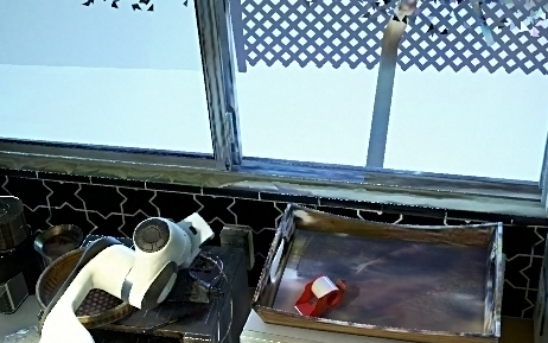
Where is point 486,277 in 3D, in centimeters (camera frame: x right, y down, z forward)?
(46.8, 23.2, 176.9)

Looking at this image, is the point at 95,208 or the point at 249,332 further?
the point at 95,208

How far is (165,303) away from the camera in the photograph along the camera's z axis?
1.84 metres

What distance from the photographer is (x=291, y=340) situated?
5.465 feet

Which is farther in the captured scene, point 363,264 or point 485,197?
point 485,197

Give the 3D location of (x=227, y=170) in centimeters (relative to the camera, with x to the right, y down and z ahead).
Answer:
(-12.3, -0.3, 214.7)

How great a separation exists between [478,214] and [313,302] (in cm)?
48.3

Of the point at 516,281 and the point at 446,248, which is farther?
the point at 516,281

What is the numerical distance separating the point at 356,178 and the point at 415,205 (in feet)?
0.61

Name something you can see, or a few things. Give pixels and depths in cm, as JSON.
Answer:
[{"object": "brown tray", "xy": [419, 291], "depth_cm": 175.7}, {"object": "coffee grinder", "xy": [14, 283], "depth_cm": 220.7}, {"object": "packing tape holder", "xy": [325, 287], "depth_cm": 169.2}]

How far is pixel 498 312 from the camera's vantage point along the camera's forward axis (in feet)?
5.26

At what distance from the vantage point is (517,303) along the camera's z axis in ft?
6.79

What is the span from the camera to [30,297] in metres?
2.28

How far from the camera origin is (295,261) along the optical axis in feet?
6.11

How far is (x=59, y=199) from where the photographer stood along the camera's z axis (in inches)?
87.76

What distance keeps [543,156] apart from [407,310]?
1.836 feet

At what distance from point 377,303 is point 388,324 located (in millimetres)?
67

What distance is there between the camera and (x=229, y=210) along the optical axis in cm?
211.4
